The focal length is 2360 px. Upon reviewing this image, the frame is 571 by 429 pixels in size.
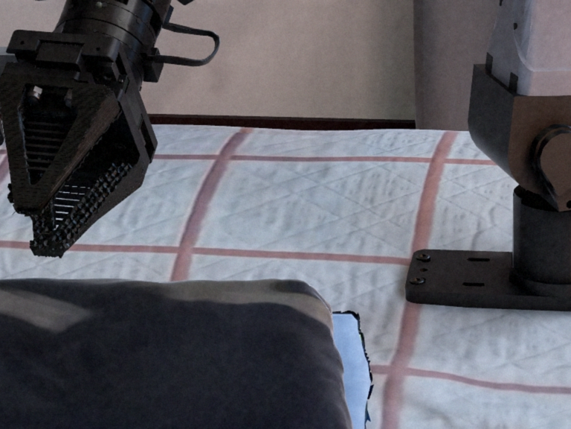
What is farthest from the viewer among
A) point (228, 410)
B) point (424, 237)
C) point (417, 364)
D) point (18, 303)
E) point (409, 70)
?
point (409, 70)

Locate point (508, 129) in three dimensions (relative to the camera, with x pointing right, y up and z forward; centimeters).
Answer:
(13.9, 5.3, 147.7)

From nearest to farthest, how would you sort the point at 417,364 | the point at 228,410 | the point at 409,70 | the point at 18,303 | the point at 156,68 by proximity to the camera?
the point at 228,410
the point at 18,303
the point at 156,68
the point at 417,364
the point at 409,70

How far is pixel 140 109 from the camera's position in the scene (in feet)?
4.41

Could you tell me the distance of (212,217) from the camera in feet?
5.53

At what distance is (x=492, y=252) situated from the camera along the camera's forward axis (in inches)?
62.90

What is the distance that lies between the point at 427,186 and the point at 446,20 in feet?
3.45

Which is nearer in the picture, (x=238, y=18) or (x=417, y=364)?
(x=417, y=364)

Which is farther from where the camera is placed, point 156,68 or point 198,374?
point 156,68

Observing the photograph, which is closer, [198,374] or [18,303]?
[198,374]

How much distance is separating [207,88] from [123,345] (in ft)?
5.85

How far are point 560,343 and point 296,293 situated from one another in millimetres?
281

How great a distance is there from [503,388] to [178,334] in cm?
28.9

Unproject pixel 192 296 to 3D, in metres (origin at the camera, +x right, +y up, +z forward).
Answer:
(-0.049, -0.043, 1.261)

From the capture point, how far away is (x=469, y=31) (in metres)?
2.75

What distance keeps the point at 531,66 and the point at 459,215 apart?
0.23 metres

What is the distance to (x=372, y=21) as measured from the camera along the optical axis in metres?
2.91

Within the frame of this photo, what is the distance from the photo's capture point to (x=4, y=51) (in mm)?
1347

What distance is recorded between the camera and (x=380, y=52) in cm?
291.9

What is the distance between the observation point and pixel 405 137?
71.90 inches

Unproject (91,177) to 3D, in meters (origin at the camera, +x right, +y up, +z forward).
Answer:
(-0.110, 0.021, 1.346)

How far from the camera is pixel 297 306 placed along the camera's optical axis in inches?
49.34

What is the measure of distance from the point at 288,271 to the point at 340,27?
1.34m
